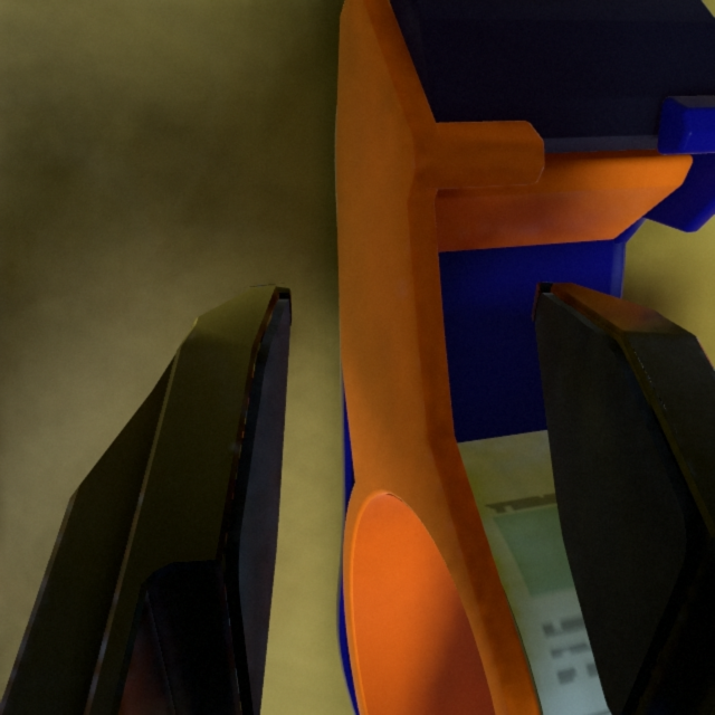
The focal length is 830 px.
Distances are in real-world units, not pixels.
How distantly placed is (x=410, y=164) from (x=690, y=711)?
0.070 meters

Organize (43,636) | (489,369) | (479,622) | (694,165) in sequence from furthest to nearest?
(489,369) > (694,165) > (479,622) > (43,636)

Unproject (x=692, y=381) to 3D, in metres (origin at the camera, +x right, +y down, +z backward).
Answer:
(0.030, 0.002, -0.073)

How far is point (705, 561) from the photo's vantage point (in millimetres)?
61

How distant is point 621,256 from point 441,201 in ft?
0.167

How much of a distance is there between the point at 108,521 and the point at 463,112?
7.3 cm

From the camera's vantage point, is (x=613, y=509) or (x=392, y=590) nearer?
(x=613, y=509)

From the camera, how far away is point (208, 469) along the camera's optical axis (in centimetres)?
6.6

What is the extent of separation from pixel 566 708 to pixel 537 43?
3.46 inches

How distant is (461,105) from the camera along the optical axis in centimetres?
11.2

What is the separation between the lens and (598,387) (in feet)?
0.271

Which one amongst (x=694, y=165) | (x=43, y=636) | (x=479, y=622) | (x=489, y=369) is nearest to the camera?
(x=43, y=636)

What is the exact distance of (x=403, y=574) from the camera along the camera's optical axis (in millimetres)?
165

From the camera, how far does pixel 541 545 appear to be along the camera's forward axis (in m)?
0.110

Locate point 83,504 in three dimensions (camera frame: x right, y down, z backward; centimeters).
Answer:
(-2.4, 1.3, -7.1)

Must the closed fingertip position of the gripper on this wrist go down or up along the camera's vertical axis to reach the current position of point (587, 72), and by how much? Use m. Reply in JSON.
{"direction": "up", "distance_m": 0.033}

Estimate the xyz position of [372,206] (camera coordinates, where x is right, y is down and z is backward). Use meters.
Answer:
(0.002, -0.023, -0.125)

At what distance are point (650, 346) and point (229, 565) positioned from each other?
4.3cm

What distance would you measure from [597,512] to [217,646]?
0.129 ft

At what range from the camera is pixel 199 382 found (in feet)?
0.243

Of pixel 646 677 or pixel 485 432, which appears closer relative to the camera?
pixel 646 677

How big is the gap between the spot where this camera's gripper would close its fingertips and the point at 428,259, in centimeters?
0.6

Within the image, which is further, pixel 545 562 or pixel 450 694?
pixel 450 694

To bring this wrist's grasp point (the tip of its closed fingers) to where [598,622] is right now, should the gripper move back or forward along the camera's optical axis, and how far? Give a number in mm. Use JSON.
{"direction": "back", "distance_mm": 29}

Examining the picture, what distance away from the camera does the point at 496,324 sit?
0.518 feet

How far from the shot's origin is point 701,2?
12.9 cm

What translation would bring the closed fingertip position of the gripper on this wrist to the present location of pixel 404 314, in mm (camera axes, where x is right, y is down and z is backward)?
(-2, 2, -7)
